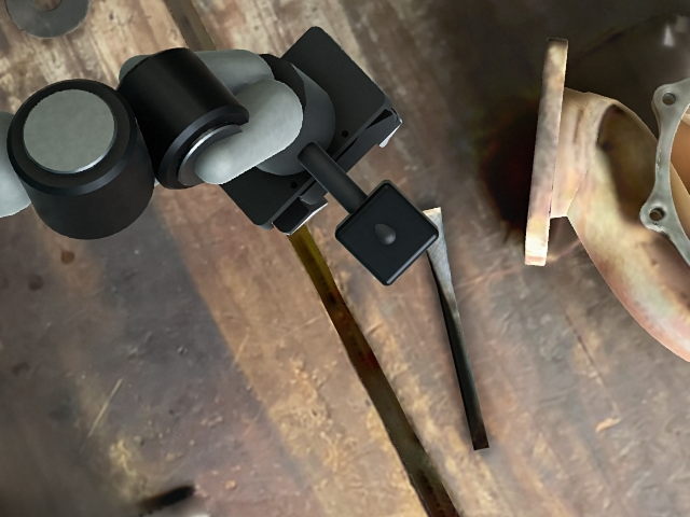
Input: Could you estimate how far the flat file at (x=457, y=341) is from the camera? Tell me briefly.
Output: Relative to the camera, the flat file at (x=457, y=341) sits at a depth of 1192 millimetres.
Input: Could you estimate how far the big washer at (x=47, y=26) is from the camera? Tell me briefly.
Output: Relative to the camera, the big washer at (x=47, y=26) sits at a depth of 1254 millimetres.
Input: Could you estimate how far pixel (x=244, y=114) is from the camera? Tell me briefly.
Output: Relative to the camera, pixel (x=244, y=114) sits at a depth of 1004 millimetres.
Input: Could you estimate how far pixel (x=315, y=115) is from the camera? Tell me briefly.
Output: Relative to the camera, pixel (x=315, y=115) sits at a depth of 1064 millimetres.
